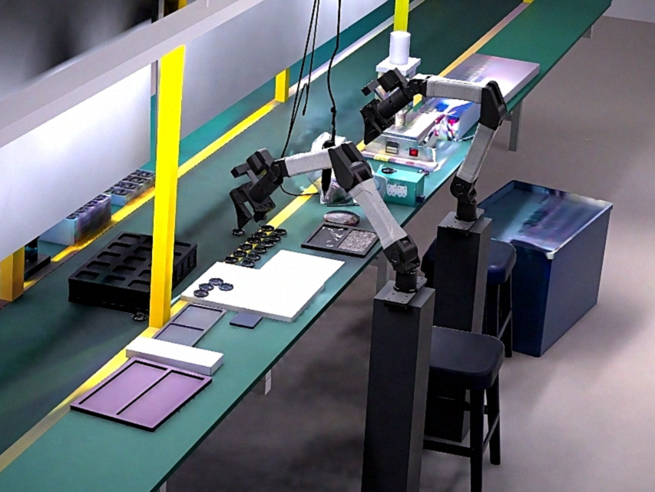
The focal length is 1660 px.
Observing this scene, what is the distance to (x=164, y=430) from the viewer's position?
394.9 centimetres

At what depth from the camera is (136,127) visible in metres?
4.172

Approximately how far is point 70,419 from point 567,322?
2781mm

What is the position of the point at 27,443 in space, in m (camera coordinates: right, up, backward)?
(-0.695, -0.458, -3.857)

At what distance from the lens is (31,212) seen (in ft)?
12.266

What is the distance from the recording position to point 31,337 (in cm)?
437.0

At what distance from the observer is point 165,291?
14.481ft

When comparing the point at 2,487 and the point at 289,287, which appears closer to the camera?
the point at 2,487

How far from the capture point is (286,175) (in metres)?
4.857

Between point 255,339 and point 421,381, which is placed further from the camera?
point 421,381

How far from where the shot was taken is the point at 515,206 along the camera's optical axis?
6.425m

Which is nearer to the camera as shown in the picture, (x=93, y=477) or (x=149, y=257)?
(x=93, y=477)

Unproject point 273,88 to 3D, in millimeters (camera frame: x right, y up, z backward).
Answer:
(-209, 614, -6474)

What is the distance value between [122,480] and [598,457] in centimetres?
219.0

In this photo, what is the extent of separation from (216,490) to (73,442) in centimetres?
132.4

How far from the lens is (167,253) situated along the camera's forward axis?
4372mm

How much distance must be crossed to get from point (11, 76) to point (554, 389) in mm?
2888
